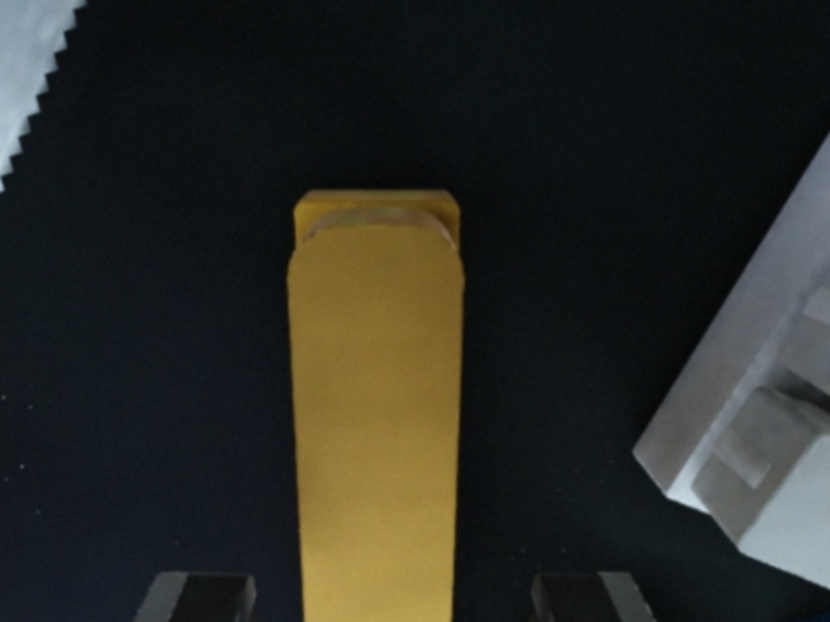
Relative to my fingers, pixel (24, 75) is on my left.
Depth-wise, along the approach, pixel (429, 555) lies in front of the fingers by 15 mm.
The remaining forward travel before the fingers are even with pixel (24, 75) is 55 mm.
